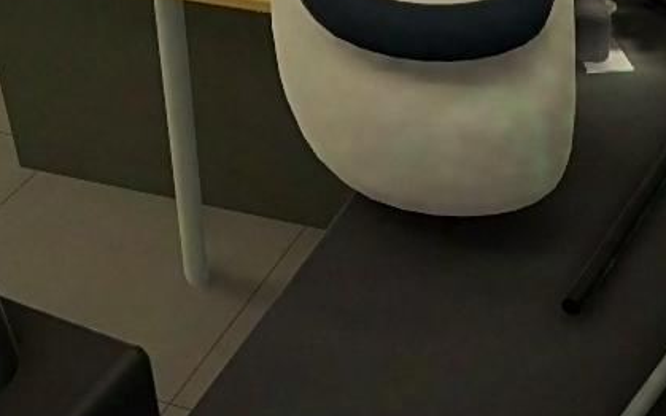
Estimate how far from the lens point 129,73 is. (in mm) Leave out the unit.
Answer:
2388
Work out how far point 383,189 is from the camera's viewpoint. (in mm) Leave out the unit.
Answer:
433
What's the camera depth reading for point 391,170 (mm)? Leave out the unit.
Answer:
425
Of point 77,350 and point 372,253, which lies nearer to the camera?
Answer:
point 77,350
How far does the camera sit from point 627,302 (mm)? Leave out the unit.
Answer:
419
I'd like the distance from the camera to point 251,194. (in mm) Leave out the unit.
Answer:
2428
